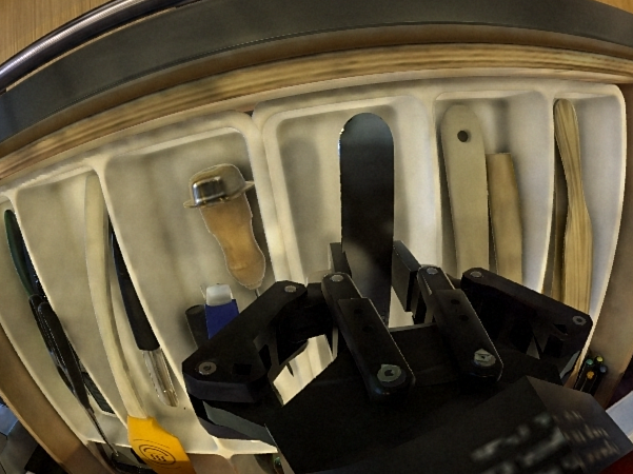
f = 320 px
(1) gripper-frame offset to the wooden handled utensil near (246,269)?
[A] left by 6.8 centimeters / up by 2.1 centimeters / forward by 3.0 centimeters
[B] right by 6.8 centimeters / up by 2.1 centimeters / forward by 3.0 centimeters
[C] right by 6.8 centimeters / down by 2.1 centimeters / forward by 3.0 centimeters
[D] left by 6.8 centimeters / down by 2.1 centimeters / forward by 3.0 centimeters
Solution: D
(2) Depth to the green knife near (17,238), please.
[A] 14.1 centimeters
[B] 20.8 centimeters
Solution: B
(3) Estimate how far the green knife near (17,238) sits to the left or right of the gripper tips.
[A] right by 29.1 centimeters
[B] left by 29.1 centimeters
Solution: B
